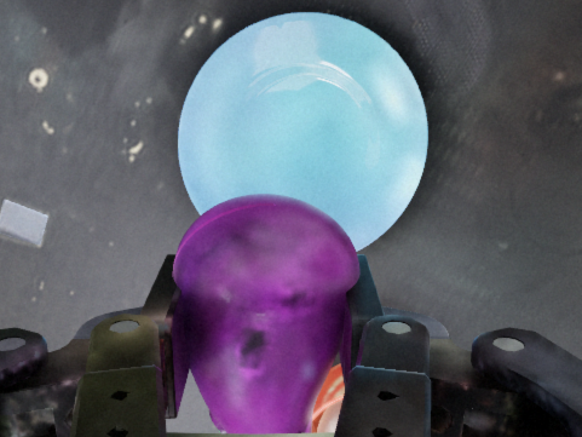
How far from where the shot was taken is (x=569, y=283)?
0.294 metres

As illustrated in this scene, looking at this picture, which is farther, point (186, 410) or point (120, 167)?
point (186, 410)

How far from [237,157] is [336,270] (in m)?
0.138

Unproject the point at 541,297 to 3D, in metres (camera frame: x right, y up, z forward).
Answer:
(0.109, -0.034, 0.296)

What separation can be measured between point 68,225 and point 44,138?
0.038 metres

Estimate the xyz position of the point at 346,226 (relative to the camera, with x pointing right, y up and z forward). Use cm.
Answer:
(2.2, -0.3, 27.5)

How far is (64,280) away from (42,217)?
0.096 ft

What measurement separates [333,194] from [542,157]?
0.286 feet

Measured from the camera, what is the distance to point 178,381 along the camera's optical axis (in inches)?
5.42

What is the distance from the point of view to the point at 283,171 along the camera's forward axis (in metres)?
0.273

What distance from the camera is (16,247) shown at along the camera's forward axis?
0.291m

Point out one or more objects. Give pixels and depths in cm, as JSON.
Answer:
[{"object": "purple eggplant", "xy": [275, 271], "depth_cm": 13.4}]

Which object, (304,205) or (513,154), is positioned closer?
(304,205)

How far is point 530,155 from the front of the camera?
0.279 m

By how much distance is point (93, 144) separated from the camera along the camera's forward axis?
0.913 feet

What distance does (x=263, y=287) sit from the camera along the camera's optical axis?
5.27 inches

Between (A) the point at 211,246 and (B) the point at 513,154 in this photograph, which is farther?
(B) the point at 513,154

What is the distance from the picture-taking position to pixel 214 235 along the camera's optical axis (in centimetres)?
14.1
